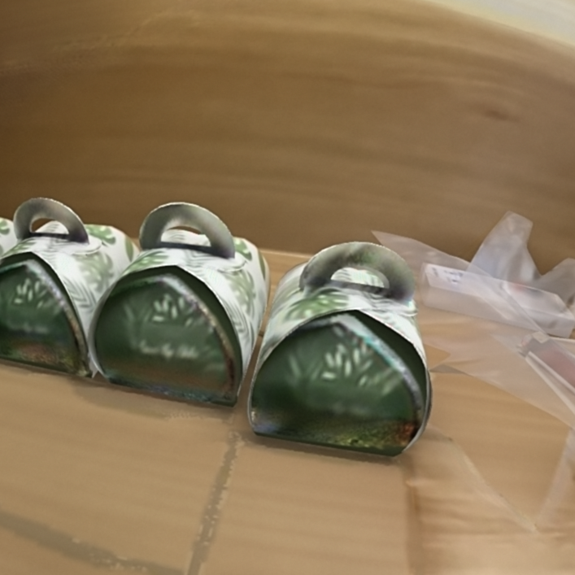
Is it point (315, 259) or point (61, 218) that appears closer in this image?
point (315, 259)

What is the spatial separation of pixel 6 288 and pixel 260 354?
0.125 meters

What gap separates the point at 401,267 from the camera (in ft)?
0.539

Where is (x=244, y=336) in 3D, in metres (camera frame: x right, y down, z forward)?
(-0.017, 0.019, 0.178)

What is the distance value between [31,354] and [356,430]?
0.153 meters

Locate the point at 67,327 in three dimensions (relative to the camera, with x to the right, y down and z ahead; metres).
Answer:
(-0.097, 0.016, 0.183)

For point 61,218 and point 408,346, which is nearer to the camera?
point 408,346

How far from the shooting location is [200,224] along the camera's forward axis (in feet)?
0.603

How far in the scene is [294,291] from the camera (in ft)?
0.600

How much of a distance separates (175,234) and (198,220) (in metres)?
0.028

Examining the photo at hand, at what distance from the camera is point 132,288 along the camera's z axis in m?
0.185

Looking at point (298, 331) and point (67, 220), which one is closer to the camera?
point (298, 331)

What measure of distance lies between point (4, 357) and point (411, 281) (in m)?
0.196

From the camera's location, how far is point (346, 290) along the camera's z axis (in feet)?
0.568

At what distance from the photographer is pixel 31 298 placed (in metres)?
0.184

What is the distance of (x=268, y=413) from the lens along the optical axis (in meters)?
0.168

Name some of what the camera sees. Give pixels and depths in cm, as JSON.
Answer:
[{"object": "leaf print gift box", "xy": [32, 281], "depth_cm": 18.6}]

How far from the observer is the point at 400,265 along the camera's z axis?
0.164 m
